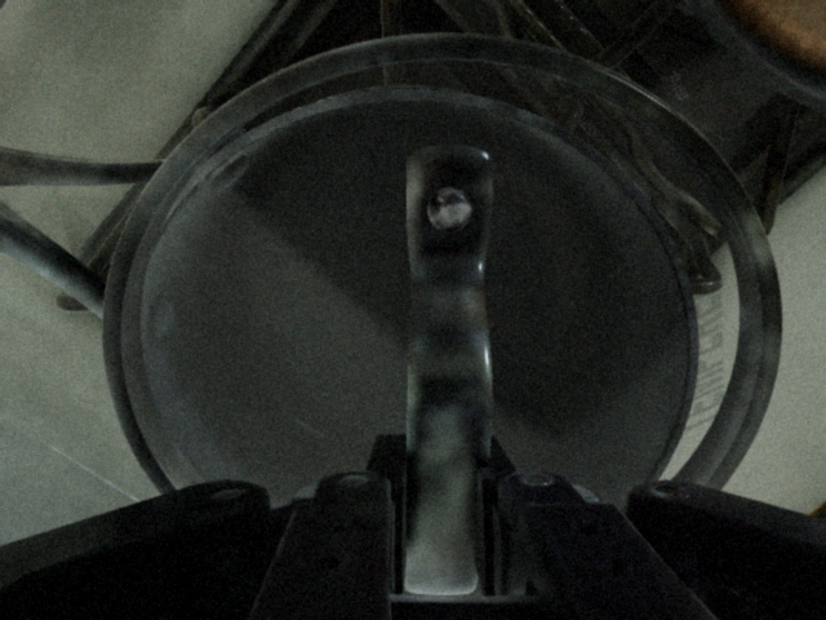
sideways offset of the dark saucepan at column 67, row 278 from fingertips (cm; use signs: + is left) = +9.5
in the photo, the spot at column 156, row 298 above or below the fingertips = above
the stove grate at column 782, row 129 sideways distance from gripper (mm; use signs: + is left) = -137
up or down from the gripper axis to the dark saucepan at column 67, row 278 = up
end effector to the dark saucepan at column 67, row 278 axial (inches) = 0.7
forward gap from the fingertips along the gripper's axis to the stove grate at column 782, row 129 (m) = 0.095
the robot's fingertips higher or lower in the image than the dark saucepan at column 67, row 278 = lower
